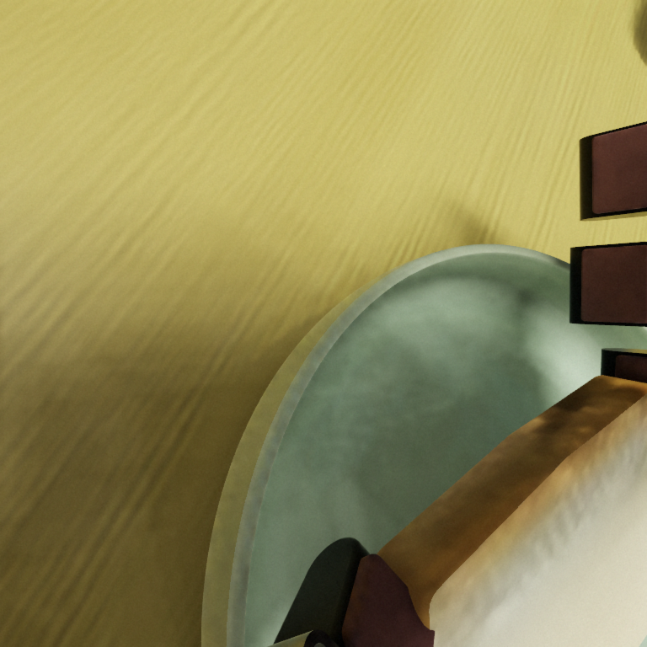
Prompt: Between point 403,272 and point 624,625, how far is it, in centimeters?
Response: It comes to 13.7 centimeters.

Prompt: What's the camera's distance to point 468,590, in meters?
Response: It's 0.114 meters away.

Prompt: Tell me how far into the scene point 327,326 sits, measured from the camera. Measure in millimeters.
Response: 139 millimeters, roughly.

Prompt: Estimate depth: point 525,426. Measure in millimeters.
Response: It's 148 millimeters away.

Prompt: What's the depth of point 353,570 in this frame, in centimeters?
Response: Roughly 10.5 centimeters from the viewpoint.

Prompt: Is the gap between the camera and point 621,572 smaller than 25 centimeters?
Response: Yes

